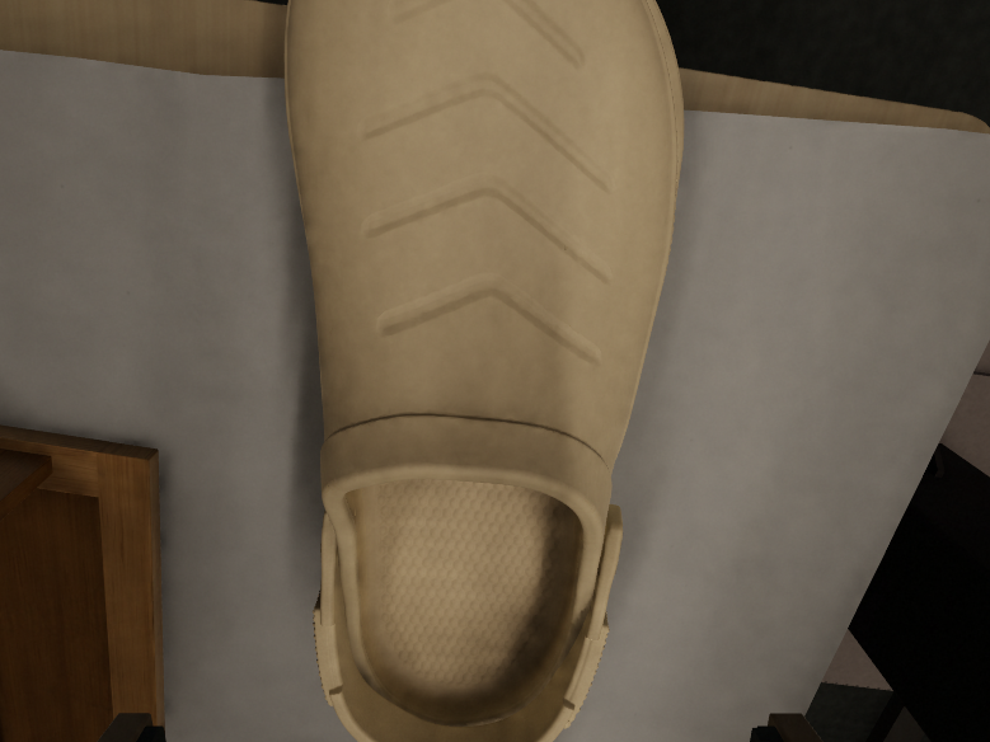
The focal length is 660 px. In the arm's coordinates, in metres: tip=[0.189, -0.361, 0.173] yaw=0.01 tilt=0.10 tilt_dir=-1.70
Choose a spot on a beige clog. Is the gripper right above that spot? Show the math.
Beige clog: at (433, 264)
Going straight down, the gripper lands at: (465, 400)
Gap right in the picture ~ -0.006 m
Gap up in the picture ~ 0.053 m
Picture right, in the arm's axes = (cos(yaw), sin(yaw)) = (cos(0.01), sin(0.01)) = (1.000, 0.010)
Picture up, in the arm's axes = (-sin(yaw), cos(yaw)) = (-0.010, 1.000)
Move = gap right * picture right + gap up * picture up = -0.006 * (1.000, 0.010) + 0.053 * (-0.010, 1.000) = (-0.007, 0.053) m
Goal = tip + move = (0.189, -0.361) + (-0.007, 0.053) = (0.182, -0.308) m
Distance to move = sqrt((-0.007)**2 + 0.053**2) = 0.053 m
Lined up (within 0.02 m)? 0.053 >= 0.02, so no
